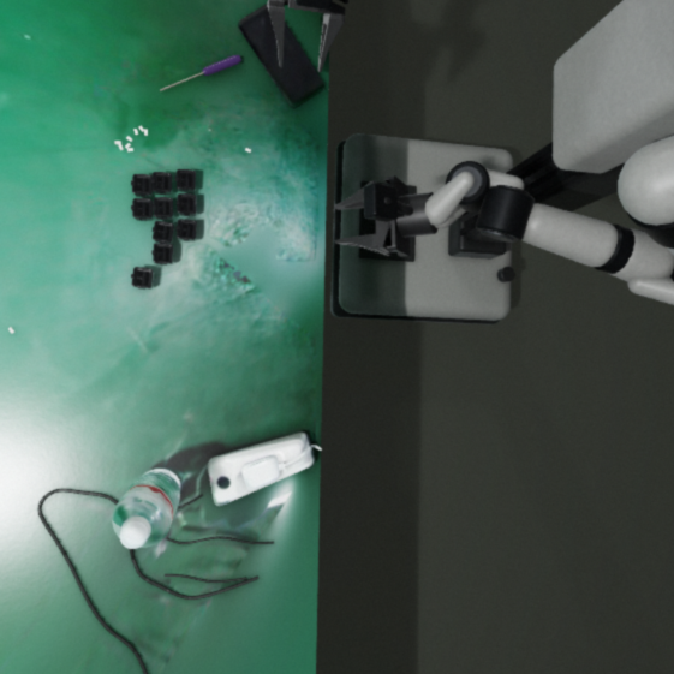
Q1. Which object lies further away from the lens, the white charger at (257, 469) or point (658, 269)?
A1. white charger at (257, 469)

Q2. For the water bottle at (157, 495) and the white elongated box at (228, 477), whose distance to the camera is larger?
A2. white elongated box

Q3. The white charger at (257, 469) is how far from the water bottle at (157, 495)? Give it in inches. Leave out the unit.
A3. 6.5

